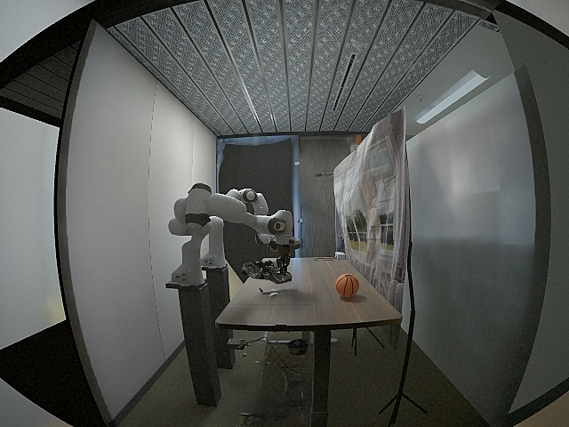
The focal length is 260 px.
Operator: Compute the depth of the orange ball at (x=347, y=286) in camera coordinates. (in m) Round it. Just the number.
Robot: 1.2
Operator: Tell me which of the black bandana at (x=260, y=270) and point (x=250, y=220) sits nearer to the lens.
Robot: point (x=250, y=220)
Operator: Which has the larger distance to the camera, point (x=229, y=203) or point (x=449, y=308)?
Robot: point (x=449, y=308)
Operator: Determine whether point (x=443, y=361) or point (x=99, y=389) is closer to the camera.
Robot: point (x=99, y=389)
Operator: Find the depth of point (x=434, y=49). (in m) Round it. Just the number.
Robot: 1.4
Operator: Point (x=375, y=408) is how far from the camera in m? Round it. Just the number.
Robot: 1.3
